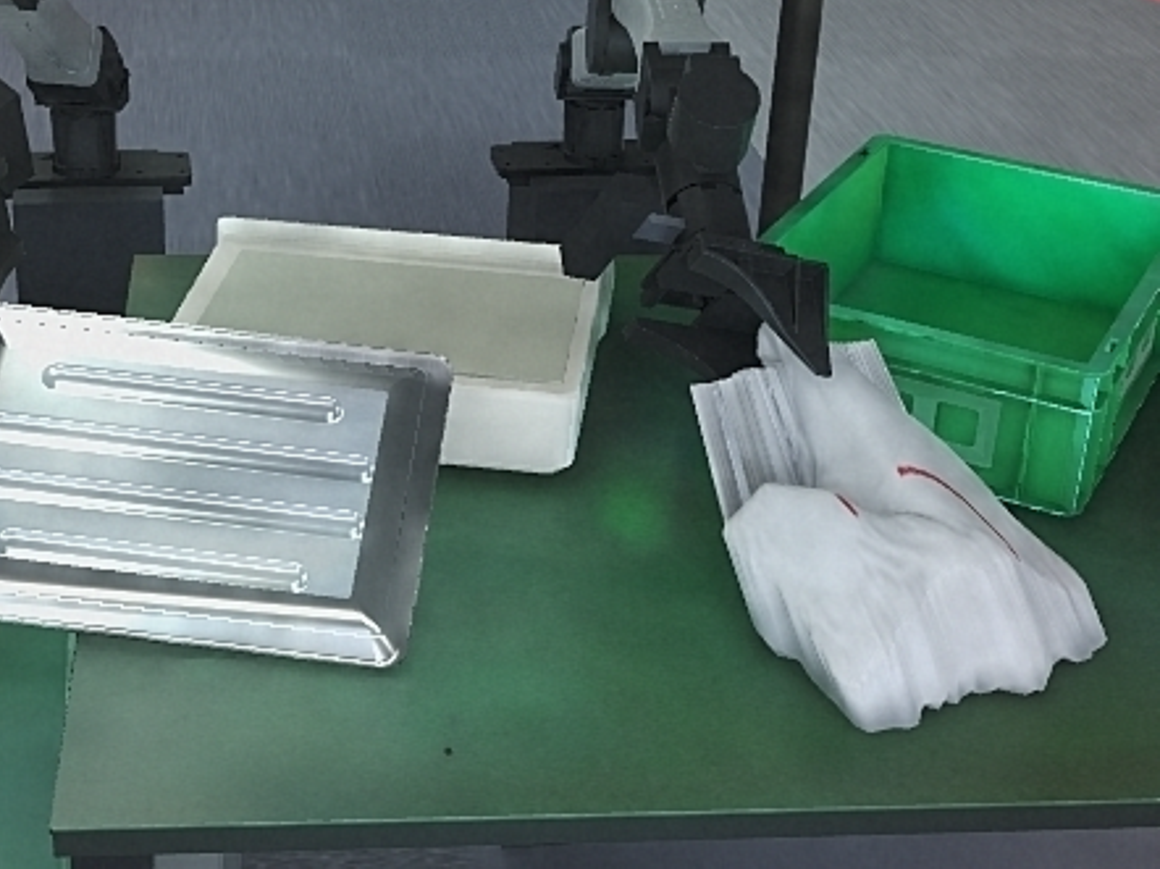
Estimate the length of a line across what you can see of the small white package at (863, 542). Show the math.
True span ≈ 27.3 cm
Endpoints: (720, 378), (993, 690)
Apparent span = √((993 - 720)² + (690 - 378)²) = 415 px
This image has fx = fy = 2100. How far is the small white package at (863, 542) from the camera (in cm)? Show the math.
Distance from the camera = focal length × true span / apparent span = 2100 × 27.3 / 415 = 138.1 cm
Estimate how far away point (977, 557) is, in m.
1.303
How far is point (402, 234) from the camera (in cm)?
170.2
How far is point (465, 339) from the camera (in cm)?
154.6
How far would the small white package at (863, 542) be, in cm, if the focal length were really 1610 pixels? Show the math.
Distance from the camera = focal length × true span / apparent span = 1610 × 27.3 / 415 = 105.9 cm
